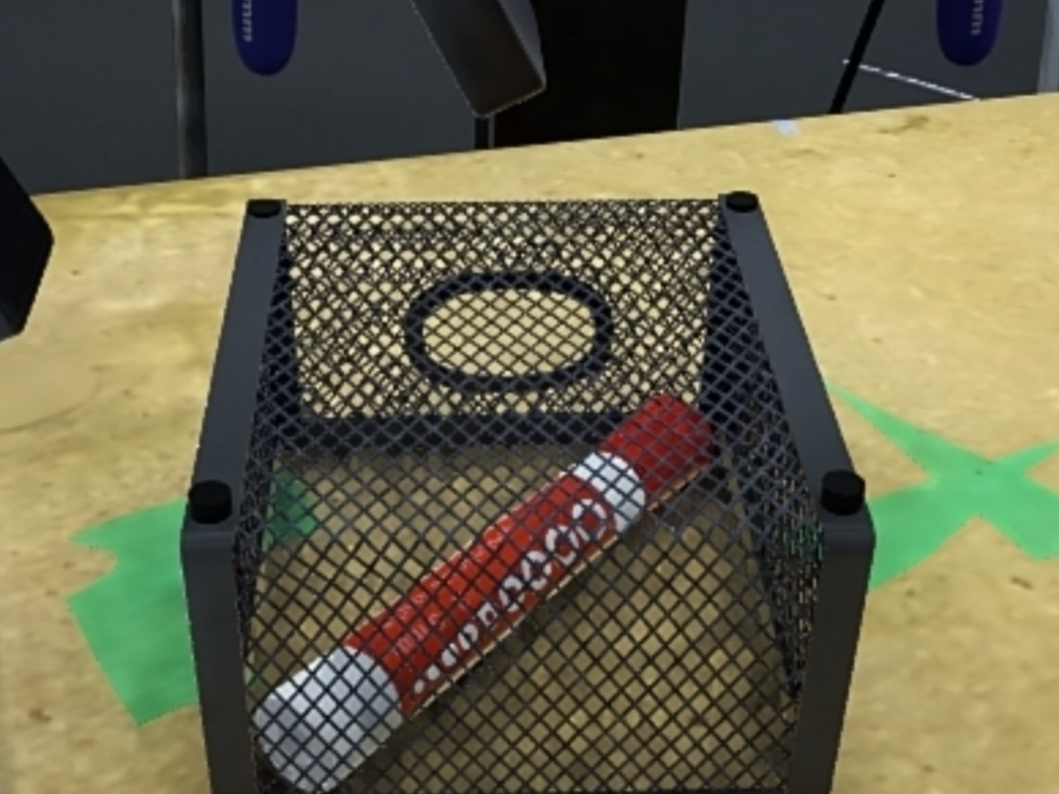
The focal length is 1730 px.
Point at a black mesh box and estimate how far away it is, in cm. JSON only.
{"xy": [257, 366], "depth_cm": 28.7}
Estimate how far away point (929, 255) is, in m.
0.45
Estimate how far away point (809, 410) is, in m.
0.28
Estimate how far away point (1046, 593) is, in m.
0.33
